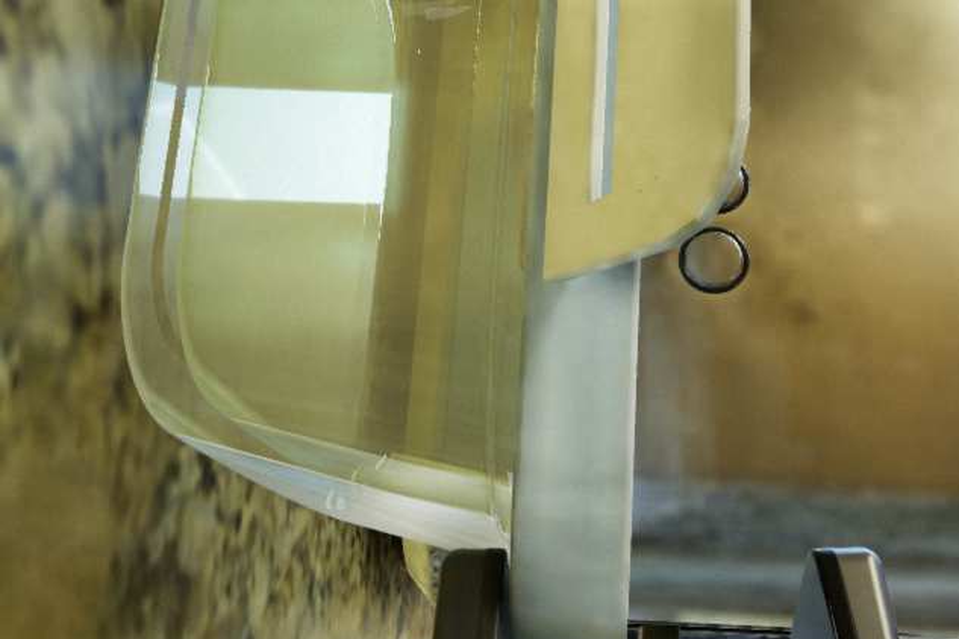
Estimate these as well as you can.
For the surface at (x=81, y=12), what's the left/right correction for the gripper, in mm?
Roughly 70mm left.
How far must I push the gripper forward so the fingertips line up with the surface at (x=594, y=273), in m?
0.015m along the approach axis.
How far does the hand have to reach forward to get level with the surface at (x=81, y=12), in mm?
56mm ahead.
